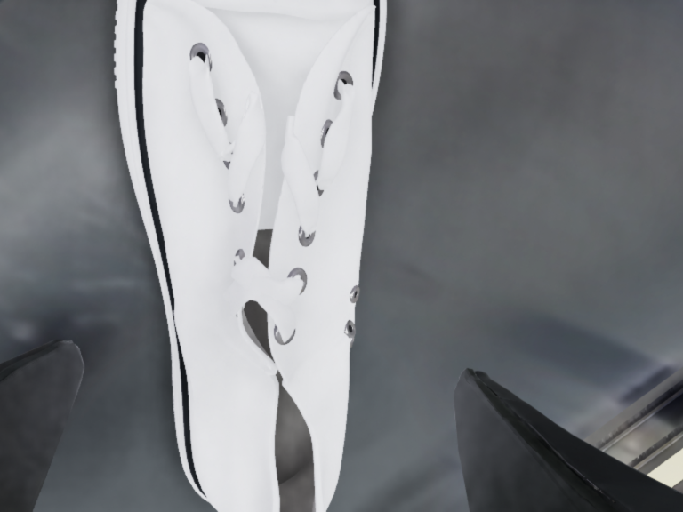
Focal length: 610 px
Which is nearest the camera out of the point at [635, 5] and the point at [47, 402]?
the point at [47, 402]

how far away is the point at [651, 102] from the camera in this shot
Round it.
approx. 29cm

Please identify which of the point at [474, 234] and the point at [188, 128] is nearest the camera.
the point at [188, 128]

Depth reading at the point at [12, 491]? Round it.
approx. 11cm

